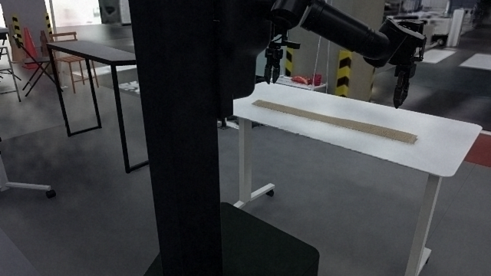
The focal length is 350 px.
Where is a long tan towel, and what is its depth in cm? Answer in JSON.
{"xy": [354, 126], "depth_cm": 149.5}
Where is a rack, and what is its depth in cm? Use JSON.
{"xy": [281, 80], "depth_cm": 363.6}
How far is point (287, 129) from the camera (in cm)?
148.2
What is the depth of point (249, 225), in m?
1.639
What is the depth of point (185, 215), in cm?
109.5
